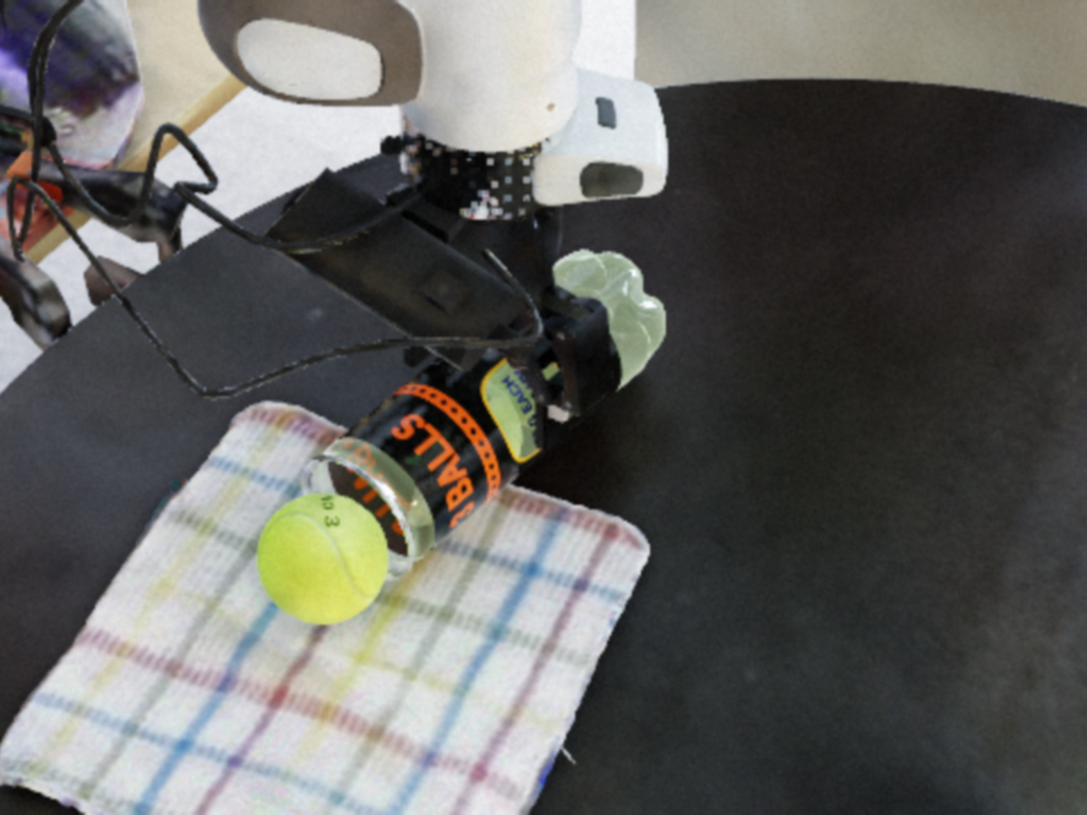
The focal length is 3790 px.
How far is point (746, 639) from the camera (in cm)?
194.7
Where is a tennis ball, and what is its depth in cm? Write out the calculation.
Pixel: (318, 567)
Edges: (321, 493), (321, 624)
Size in the image = 624 - 493 = 131 px
True size: about 6.6 cm
Depth = focal length * true size / size in the image = 3790 * 6.6 / 131 = 190.9 cm
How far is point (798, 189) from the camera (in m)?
2.171
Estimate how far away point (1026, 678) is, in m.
1.932
